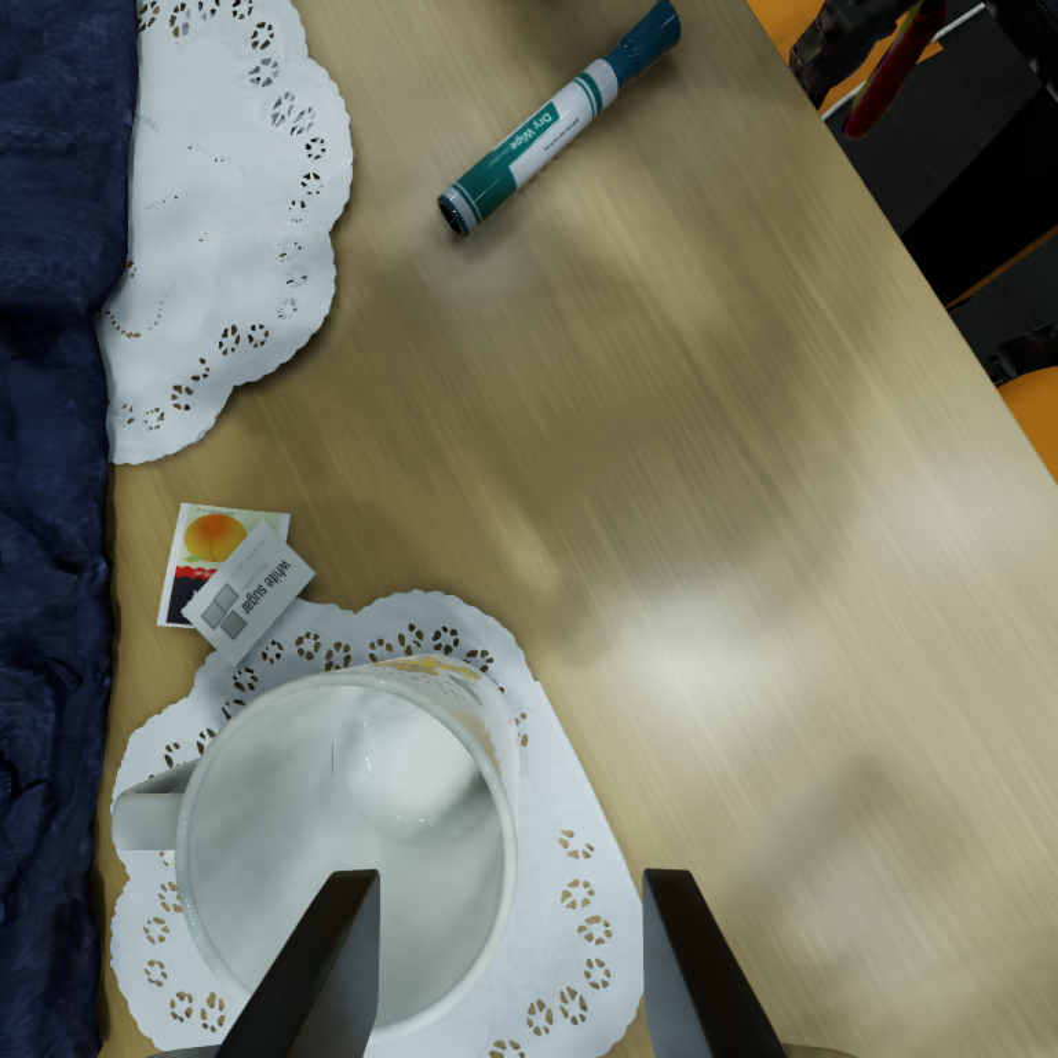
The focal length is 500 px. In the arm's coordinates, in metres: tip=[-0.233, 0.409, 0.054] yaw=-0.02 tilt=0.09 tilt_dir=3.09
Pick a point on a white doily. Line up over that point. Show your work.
White doily: pixel (201, 68)
Going straight down, the gripper lands at: (552, 693)
Error right in the picture ≈ -0.175 m
Error up in the picture ≈ 0.308 m
Picture right, in the arm's axes = (cos(yaw), sin(yaw)) = (cos(-0.02), sin(-0.02)) = (1.000, -0.020)
Picture up, in the arm's axes = (-sin(yaw), cos(yaw)) = (0.020, 1.000)
Move = error right × picture right + error up × picture up = -0.175 × (1.000, -0.020) + 0.308 × (0.020, 1.000) = (-0.169, 0.311) m
Goal = tip + move = (-0.233, 0.409) + (-0.169, 0.311) = (-0.402, 0.720) m
Distance to move = √((-0.169)² + 0.311²) = 0.354 m
Lined up before moving (within 0.02 m)? 0.354 ≥ 0.02, so no
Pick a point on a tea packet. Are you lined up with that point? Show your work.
Tea packet: pixel (197, 553)
Going straight down, the gripper lands at: (552, 693)
Error right in the picture ≈ -0.165 m
Error up in the picture ≈ 0.063 m
Picture right, in the arm's axes = (cos(yaw), sin(yaw)) = (cos(-0.02), sin(-0.02)) = (1.000, -0.020)
Picture up, in the arm's axes = (-sin(yaw), cos(yaw)) = (0.020, 1.000)
Move = error right × picture right + error up × picture up = -0.165 × (1.000, -0.020) + 0.063 × (0.020, 1.000) = (-0.164, 0.066) m
Goal = tip + move = (-0.233, 0.409) + (-0.164, 0.066) = (-0.397, 0.475) m
Distance to move = √((-0.164)² + 0.066²) = 0.177 m
Lined up (within 0.02 m)? 0.177 ≥ 0.02, so no
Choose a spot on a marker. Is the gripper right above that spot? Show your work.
Marker: pixel (467, 207)
Going straight down, the gripper lands at: (552, 693)
Error right in the picture ≈ -0.034 m
Error up in the picture ≈ 0.213 m
Picture right, in the arm's axes = (cos(yaw), sin(yaw)) = (cos(-0.02), sin(-0.02)) = (1.000, -0.020)
Picture up, in the arm's axes = (-sin(yaw), cos(yaw)) = (0.020, 1.000)
Move = error right × picture right + error up × picture up = -0.034 × (1.000, -0.020) + 0.213 × (0.020, 1.000) = (-0.030, 0.214) m
Goal = tip + move = (-0.233, 0.409) + (-0.030, 0.214) = (-0.263, 0.623) m
Distance to move = √((-0.030)² + 0.214²) = 0.216 m
Lined up (within 0.02 m)? 0.216 ≥ 0.02, so no
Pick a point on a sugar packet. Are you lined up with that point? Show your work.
Sugar packet: pixel (234, 599)
Going straight down, the gripper lands at: (552, 693)
Error right in the picture ≈ -0.144 m
Error up in the picture ≈ 0.041 m
Picture right, in the arm's axes = (cos(yaw), sin(yaw)) = (cos(-0.02), sin(-0.02)) = (1.000, -0.020)
Picture up, in the arm's axes = (-sin(yaw), cos(yaw)) = (0.020, 1.000)
Move = error right × picture right + error up × picture up = -0.144 × (1.000, -0.020) + 0.041 × (0.020, 1.000) = (-0.143, 0.044) m
Goal = tip + move = (-0.233, 0.409) + (-0.143, 0.044) = (-0.376, 0.453) m
Distance to move = √((-0.143)² + 0.044²) = 0.150 m
Lined up (within 0.02 m)? 0.150 ≥ 0.02, so no
